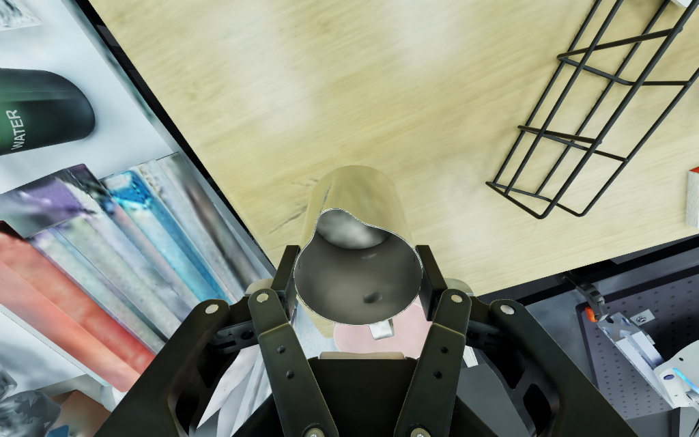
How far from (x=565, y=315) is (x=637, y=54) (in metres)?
0.447

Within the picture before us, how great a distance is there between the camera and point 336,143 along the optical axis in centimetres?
28.6

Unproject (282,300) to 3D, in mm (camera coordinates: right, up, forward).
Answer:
(-30, -37, 115)

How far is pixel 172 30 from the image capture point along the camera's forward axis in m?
0.237

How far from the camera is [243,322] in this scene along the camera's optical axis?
0.332 feet

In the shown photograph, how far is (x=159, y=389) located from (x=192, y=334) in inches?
0.72

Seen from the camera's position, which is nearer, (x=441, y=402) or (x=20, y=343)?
(x=441, y=402)

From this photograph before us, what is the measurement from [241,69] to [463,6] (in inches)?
8.57

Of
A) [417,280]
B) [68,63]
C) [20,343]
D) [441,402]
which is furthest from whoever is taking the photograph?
[20,343]

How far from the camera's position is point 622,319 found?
0.457m

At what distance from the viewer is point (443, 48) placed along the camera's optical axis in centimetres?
24.4

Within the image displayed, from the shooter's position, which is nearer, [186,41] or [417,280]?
[417,280]

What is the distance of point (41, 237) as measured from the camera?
0.231 metres

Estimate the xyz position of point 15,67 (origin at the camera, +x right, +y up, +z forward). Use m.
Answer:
(-0.392, 0.177, 0.294)

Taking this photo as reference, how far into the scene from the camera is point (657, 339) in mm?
494

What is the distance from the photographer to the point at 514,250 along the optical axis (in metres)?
0.355

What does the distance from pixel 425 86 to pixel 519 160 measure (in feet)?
0.472
